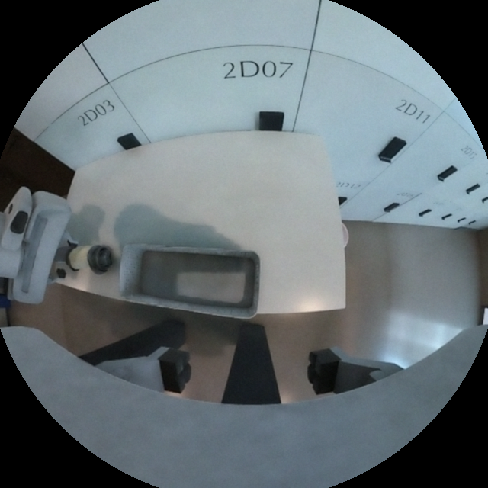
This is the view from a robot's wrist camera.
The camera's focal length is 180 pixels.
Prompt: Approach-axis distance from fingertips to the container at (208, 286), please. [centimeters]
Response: ~22.6 centimeters.

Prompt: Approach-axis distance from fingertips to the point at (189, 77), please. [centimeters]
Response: ~7.6 centimeters.

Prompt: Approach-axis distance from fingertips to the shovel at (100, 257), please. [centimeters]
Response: ~19.1 centimeters.

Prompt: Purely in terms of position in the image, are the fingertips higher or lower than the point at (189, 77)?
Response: Lower.

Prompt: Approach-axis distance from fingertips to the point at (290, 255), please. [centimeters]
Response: ~23.0 centimeters.

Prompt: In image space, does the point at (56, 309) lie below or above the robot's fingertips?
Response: Above.

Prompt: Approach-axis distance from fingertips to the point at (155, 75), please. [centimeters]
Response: ~5.0 centimeters.

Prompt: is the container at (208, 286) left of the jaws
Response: Yes.

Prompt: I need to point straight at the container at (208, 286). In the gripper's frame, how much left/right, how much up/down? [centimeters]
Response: Left: 7.6 centimeters, then up: 2.3 centimeters.

